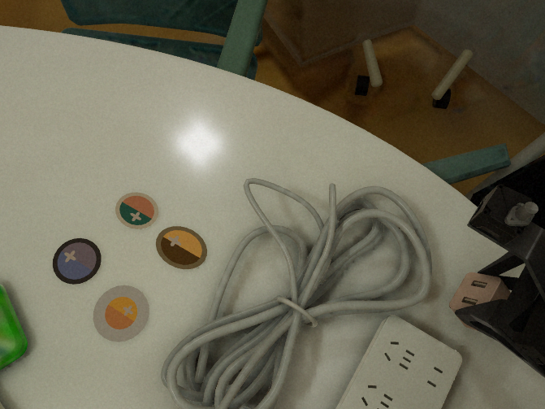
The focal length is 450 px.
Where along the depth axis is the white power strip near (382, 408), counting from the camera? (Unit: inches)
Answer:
Around 14.3 in
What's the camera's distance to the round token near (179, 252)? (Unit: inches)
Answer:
Around 17.9 in
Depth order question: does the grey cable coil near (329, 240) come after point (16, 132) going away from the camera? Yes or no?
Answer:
No
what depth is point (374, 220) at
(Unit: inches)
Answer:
Around 17.8 in
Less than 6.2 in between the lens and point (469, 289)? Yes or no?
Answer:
No
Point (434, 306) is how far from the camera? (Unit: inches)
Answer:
Around 16.8 in
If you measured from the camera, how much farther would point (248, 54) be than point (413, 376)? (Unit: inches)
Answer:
Around 12.3 in
